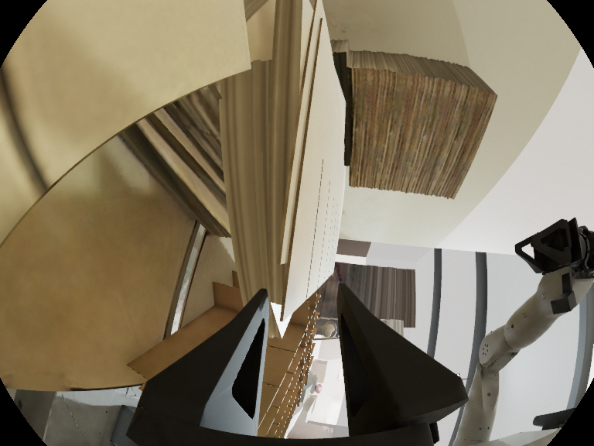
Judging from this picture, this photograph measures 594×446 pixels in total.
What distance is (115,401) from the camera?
0.29m

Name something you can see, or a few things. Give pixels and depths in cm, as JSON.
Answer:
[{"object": "slotted cardboard sheet", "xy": [316, 201], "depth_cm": 15.3}]

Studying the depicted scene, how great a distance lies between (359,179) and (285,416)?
595 millimetres

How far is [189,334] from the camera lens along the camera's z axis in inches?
12.75

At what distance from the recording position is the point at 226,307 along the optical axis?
1.420 feet

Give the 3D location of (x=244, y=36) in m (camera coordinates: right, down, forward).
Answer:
(-0.019, -0.067, 0.063)

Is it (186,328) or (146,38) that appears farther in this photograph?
(186,328)

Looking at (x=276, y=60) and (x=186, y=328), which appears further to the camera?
(x=186, y=328)

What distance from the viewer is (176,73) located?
41 millimetres

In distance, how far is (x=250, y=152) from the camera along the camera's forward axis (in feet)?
0.41

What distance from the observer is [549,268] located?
201 mm

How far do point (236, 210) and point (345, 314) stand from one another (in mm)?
88

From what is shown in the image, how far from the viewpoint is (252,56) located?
5.38 inches

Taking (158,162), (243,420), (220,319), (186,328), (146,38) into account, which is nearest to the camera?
(146,38)

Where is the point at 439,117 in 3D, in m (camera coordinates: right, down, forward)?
(0.310, -0.229, 0.398)

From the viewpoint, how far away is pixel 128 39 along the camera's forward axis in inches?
0.99

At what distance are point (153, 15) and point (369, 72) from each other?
0.46 m

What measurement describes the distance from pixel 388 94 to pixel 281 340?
50.5 cm
